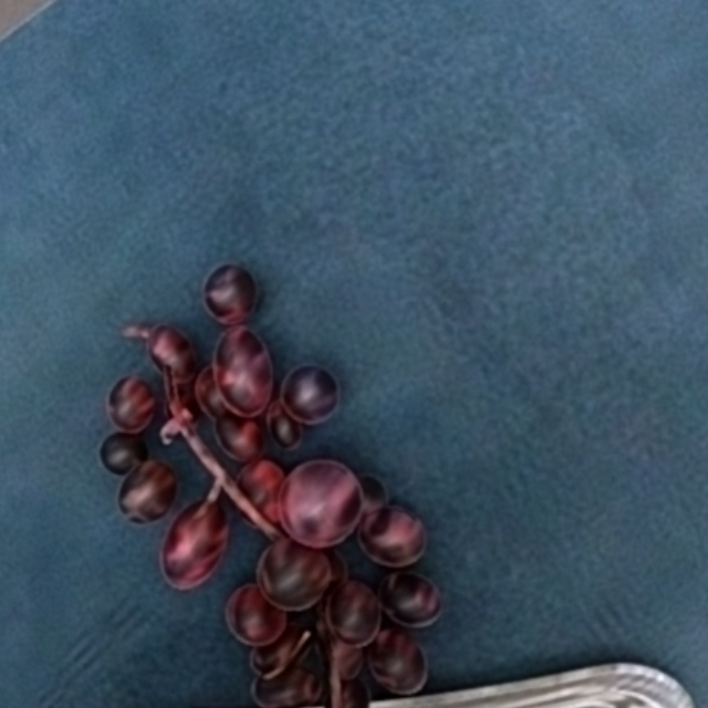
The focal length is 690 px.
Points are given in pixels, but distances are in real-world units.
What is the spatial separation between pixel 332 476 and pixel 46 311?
12.4 centimetres

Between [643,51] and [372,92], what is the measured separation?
0.094 meters

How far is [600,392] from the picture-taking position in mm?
202

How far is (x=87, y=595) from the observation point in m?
0.219

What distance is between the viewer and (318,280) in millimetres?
213

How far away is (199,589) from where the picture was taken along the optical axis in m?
0.214

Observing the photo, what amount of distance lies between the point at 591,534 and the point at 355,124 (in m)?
0.151

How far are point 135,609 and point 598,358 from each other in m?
0.175

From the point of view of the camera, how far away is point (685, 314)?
0.199 meters

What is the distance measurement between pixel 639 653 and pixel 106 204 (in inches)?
9.25

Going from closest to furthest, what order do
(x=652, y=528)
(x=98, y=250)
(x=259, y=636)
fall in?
(x=259, y=636) < (x=652, y=528) < (x=98, y=250)

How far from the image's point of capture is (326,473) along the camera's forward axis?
0.556ft

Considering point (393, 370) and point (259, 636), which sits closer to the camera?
point (259, 636)

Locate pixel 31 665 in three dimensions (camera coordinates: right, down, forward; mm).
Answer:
(-124, 116, 221)

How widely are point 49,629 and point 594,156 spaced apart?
25.0 centimetres

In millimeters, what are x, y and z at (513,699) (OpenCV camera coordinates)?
(46, 103, 182)

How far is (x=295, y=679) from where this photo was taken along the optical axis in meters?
0.176

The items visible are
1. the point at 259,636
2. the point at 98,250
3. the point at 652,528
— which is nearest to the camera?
the point at 259,636

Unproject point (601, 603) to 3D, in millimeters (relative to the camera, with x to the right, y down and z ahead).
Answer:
(79, 80, 200)

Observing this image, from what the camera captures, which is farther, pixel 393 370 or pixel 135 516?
pixel 393 370

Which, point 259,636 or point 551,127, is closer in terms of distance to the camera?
point 259,636

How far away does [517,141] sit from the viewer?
20.7cm

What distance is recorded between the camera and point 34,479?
22.2cm
